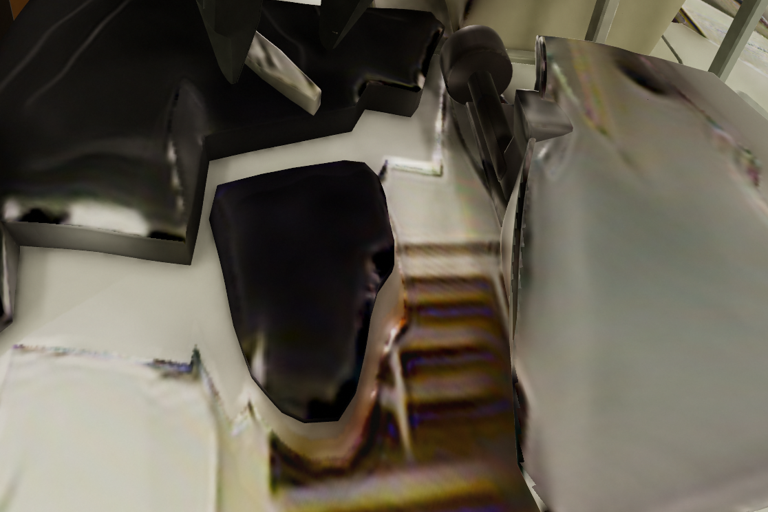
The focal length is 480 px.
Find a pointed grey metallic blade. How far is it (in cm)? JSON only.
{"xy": [260, 49], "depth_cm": 16.8}
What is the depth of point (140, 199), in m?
0.129
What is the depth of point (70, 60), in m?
0.157
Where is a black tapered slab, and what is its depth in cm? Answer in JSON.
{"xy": [284, 241], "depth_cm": 14.0}
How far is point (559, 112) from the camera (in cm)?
14.1
